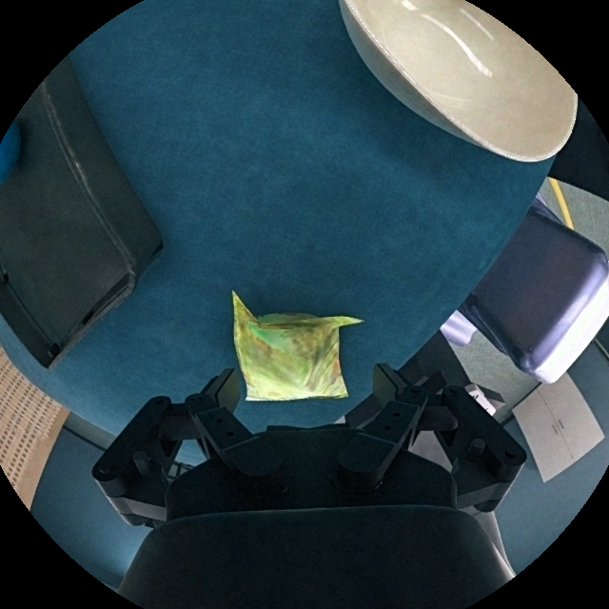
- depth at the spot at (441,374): 21.0 cm
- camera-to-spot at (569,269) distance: 15.7 cm
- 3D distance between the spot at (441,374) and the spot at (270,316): 18.4 cm
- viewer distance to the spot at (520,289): 23.1 cm
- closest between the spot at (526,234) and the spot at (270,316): The spot at (270,316)
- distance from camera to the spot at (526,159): 4.8 cm
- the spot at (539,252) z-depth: 20.7 cm
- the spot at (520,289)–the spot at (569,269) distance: 8.3 cm
